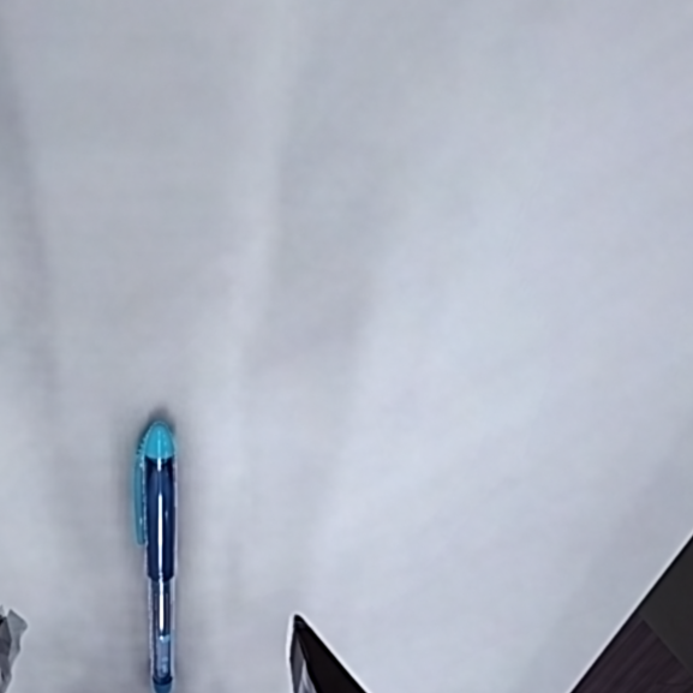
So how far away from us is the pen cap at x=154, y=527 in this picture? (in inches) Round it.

6

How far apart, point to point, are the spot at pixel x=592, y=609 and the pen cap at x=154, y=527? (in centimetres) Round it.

21

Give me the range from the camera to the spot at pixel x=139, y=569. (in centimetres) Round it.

17

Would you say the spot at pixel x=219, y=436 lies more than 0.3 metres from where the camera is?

No

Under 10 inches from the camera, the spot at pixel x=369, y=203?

Yes

